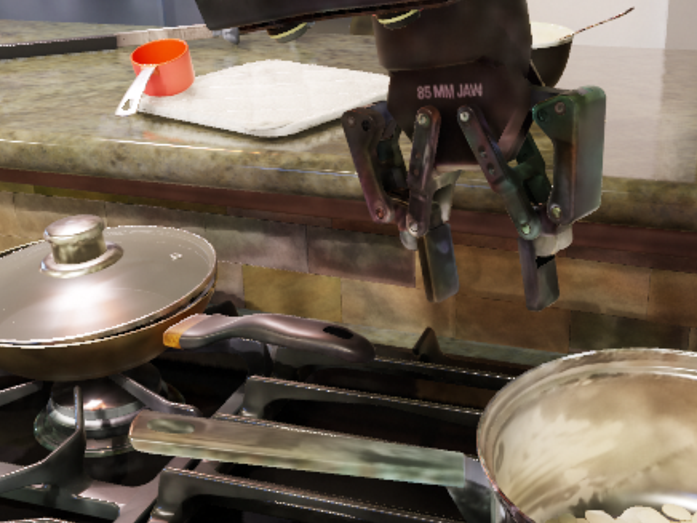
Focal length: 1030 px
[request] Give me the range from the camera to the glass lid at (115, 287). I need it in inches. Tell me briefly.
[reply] Close to 28.6 in.
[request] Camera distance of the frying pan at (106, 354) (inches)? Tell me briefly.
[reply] Roughly 27.5 in from the viewpoint.
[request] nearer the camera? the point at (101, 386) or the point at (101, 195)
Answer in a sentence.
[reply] The point at (101, 386) is in front.
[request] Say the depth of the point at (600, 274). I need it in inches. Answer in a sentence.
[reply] That's 32.1 in.
